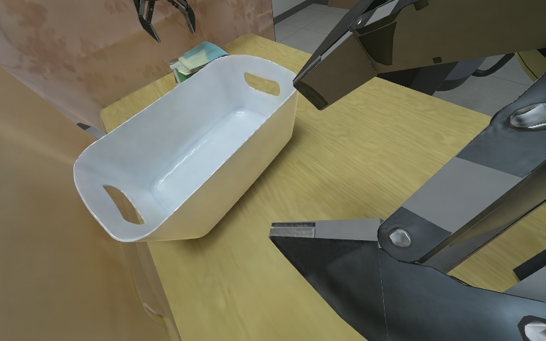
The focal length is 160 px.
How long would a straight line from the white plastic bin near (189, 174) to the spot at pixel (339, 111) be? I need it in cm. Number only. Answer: 34.7
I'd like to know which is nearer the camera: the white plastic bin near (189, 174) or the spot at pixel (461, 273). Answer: spot at pixel (461, 273)
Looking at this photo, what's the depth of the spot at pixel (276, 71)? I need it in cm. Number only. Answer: 26.4
